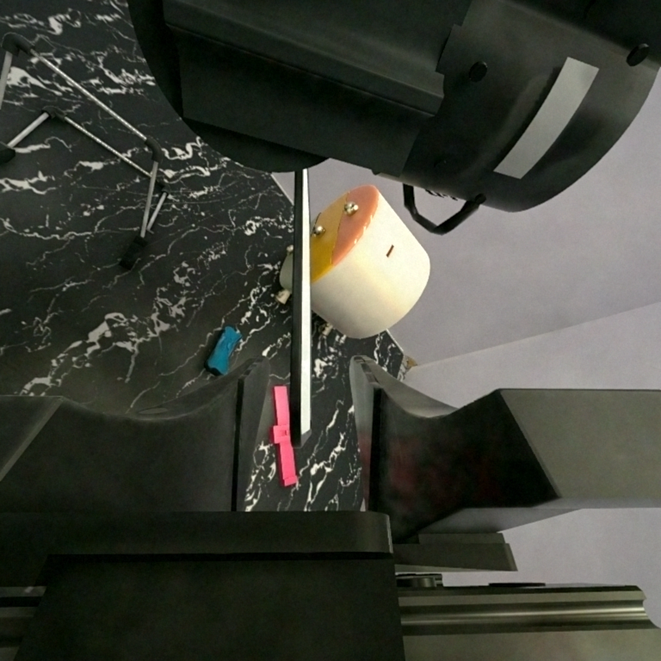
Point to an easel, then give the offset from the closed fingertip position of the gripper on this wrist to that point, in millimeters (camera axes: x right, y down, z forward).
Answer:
(14, 45), offset (-295, -285, 140)

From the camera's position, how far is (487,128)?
0.248 ft

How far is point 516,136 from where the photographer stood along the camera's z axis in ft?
0.253

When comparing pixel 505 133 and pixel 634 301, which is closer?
pixel 505 133

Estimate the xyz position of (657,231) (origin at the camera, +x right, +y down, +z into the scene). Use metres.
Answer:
(0.592, -0.178, 0.527)

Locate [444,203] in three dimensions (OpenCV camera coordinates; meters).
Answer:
(0.252, -0.280, 0.643)

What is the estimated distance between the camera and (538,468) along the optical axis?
0.030 meters

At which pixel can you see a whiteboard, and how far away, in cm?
[296,423], 14.3 cm

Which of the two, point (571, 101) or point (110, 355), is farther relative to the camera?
point (110, 355)

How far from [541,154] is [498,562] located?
102 millimetres

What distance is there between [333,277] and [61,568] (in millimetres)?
448

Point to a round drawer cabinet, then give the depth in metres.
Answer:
(381, 250), 0.462 metres

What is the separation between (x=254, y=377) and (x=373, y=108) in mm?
97

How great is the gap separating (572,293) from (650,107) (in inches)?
12.84

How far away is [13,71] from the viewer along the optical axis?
0.380 metres

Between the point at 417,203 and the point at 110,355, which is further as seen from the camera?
the point at 417,203

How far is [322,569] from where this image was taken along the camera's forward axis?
0.025 metres

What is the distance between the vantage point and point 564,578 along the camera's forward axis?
0.341 meters

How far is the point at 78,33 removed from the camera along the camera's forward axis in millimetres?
461

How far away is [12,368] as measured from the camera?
0.298 m
